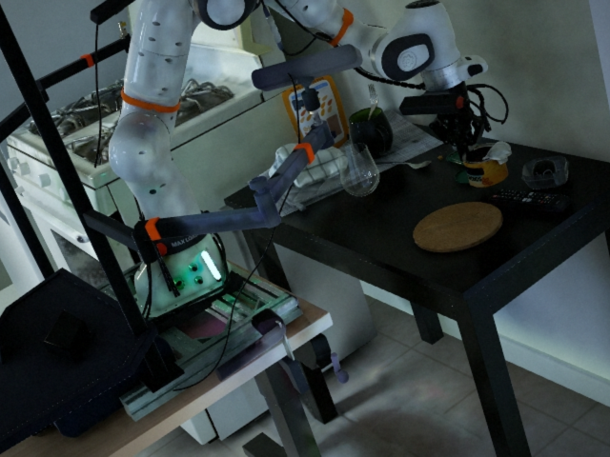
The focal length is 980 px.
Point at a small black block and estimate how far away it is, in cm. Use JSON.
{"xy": [69, 339], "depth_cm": 176.8}
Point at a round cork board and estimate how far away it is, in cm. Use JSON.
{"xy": [463, 232], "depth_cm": 196.2}
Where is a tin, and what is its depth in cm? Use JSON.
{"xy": [483, 169], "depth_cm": 204.3}
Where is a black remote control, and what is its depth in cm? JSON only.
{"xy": [508, 200], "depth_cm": 199.8}
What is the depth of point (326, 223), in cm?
221.6
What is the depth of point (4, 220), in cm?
322.7
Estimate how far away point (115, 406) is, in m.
1.82
